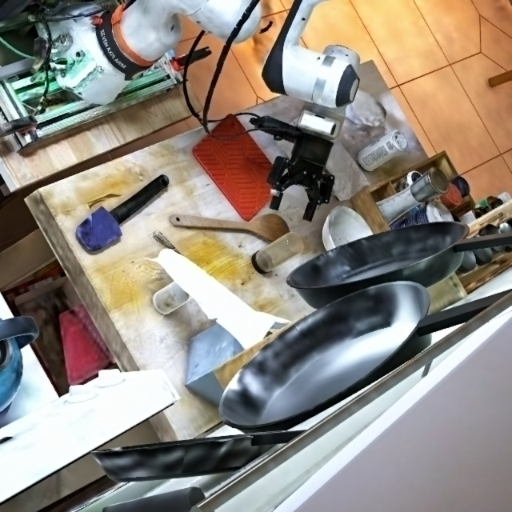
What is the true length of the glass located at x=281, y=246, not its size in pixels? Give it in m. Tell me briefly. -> It comes to about 0.10 m.
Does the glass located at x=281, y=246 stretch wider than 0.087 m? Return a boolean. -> false
